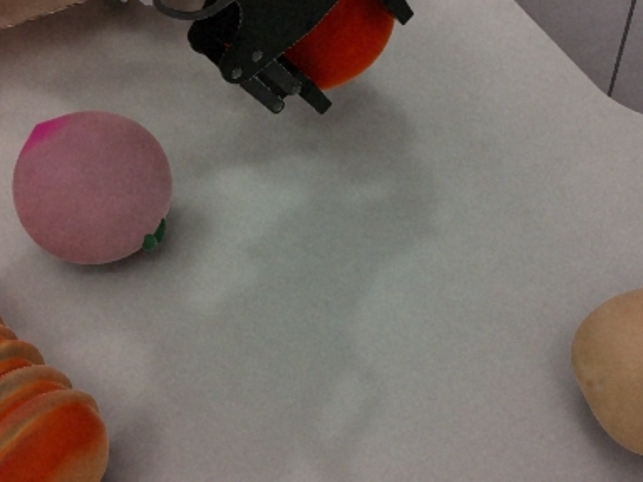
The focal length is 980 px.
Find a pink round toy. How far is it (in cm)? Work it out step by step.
Position in the image: (124, 201)
Edges: (12, 187), (172, 187)
Size in the image = 172 - 12 = 160 px
True size ≈ 6.5 cm
Depth = focal length × true size / size in the image = 980 × 6.5 / 160 = 39.8 cm
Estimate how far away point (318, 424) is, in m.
0.370
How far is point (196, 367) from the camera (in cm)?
38.9
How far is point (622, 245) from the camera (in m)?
0.433
